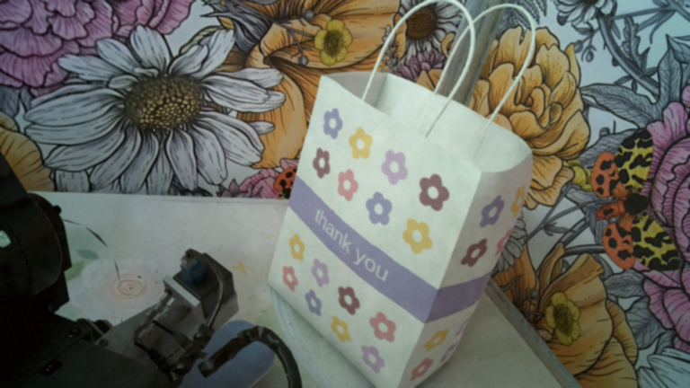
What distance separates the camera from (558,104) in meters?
0.66

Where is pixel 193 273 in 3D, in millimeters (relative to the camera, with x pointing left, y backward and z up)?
(97, -320, -51)

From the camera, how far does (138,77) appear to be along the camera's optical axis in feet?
2.19

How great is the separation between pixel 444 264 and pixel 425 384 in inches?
7.40

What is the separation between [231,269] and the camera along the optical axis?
0.62 m

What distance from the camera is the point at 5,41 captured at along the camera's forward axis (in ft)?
1.96

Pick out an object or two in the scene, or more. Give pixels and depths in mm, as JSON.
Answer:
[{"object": "white paper bag", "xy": [364, 239], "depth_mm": 471}]

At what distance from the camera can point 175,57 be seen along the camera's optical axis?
67.0cm

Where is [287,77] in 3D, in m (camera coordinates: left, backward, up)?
(0.085, -0.739, 0.171)

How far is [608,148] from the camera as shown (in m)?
0.59

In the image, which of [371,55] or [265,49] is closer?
[265,49]

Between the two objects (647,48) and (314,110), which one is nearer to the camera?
(314,110)

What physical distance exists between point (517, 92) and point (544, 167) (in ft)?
0.41

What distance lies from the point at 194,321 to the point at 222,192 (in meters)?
0.49

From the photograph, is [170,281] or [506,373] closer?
[170,281]

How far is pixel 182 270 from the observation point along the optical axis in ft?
1.06

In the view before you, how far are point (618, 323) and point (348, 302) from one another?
0.32 metres

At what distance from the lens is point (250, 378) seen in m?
0.43
